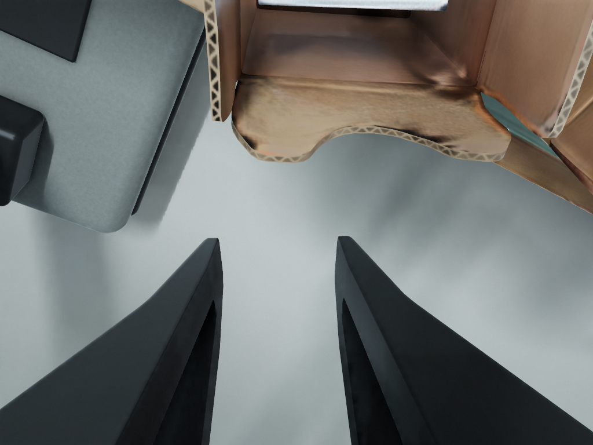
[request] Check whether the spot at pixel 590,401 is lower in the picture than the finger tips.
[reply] Yes.
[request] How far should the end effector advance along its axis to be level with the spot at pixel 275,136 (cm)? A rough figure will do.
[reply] About 7 cm.
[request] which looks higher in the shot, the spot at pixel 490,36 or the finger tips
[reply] The spot at pixel 490,36.
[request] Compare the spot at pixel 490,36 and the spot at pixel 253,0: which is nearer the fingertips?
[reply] The spot at pixel 490,36.
